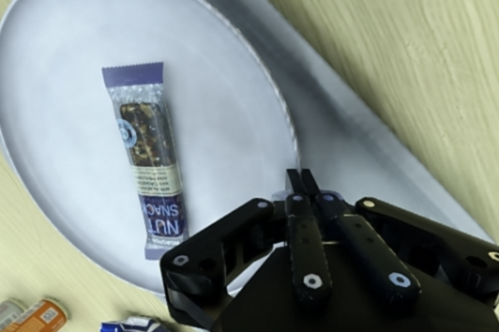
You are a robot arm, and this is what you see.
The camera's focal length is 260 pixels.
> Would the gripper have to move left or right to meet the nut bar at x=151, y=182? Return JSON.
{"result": "left"}
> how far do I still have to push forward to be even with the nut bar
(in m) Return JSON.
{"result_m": 0.021}
